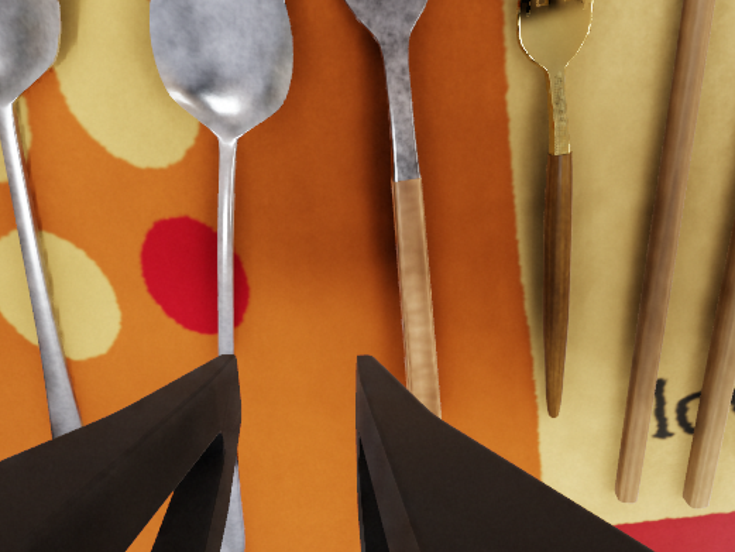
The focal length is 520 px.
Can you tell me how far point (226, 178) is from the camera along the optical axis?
13.1 centimetres

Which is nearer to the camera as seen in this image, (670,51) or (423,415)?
(423,415)

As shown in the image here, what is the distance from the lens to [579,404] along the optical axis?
0.581 feet

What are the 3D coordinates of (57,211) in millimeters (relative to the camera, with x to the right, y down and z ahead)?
(-83, -17, 135)

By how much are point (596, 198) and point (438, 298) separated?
0.168 ft

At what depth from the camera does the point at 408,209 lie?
5.31 inches

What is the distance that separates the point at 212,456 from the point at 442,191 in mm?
91

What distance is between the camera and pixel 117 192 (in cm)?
13.5

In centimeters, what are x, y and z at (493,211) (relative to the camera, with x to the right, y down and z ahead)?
(3.4, -1.8, 14.6)

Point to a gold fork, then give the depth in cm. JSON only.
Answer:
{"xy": [549, 44], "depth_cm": 12.7}

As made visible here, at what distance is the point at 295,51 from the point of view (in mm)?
124

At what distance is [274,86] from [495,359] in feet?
0.34

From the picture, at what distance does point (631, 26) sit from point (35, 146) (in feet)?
0.49

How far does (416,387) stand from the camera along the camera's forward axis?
16.0 cm

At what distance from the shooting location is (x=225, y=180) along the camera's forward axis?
13.1 centimetres

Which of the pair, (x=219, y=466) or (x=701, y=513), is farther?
(x=701, y=513)

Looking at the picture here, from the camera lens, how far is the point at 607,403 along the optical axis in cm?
17.8

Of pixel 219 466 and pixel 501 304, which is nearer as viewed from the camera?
pixel 219 466

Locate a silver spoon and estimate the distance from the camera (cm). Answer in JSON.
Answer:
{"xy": [3, 55], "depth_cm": 11.8}
